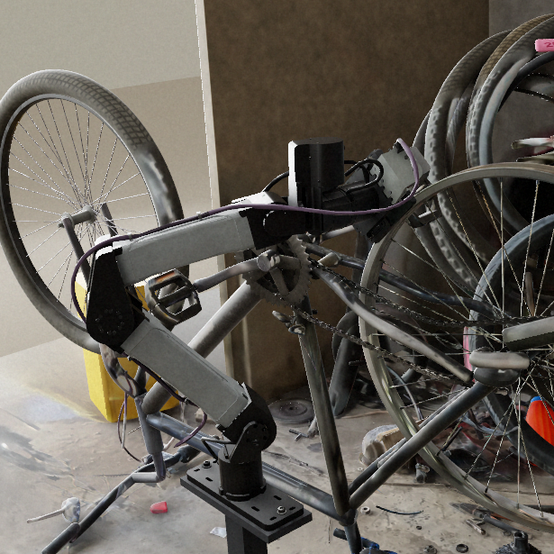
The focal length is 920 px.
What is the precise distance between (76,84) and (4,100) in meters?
0.267

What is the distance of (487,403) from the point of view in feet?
7.020

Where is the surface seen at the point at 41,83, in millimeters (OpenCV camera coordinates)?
(-501, -412, 1910)

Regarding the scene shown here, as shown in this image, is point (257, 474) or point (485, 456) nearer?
point (257, 474)

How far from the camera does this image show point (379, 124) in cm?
268.9

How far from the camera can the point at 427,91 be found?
277.1 cm

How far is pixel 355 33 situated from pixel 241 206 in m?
1.513

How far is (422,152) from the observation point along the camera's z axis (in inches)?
88.42

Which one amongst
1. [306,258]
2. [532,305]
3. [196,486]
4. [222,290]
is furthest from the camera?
[222,290]

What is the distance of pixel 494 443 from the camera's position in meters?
2.370

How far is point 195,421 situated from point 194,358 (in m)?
1.350

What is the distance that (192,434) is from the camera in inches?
54.85

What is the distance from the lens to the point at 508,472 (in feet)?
7.340

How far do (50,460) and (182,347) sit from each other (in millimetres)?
1302

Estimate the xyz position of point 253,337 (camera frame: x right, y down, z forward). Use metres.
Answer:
(-0.067, 0.169, 2.591)

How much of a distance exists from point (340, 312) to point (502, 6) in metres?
1.064

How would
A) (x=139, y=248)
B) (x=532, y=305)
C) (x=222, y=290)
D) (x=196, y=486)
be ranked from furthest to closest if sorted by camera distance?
(x=222, y=290) → (x=532, y=305) → (x=196, y=486) → (x=139, y=248)

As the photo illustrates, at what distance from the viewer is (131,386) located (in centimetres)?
203.1

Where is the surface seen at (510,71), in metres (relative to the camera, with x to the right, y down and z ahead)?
(0.558, -0.492, 2.195)

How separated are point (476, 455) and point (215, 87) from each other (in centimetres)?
111.6

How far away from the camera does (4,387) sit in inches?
112.48

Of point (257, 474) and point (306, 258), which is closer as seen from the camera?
point (257, 474)

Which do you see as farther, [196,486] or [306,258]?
[306,258]
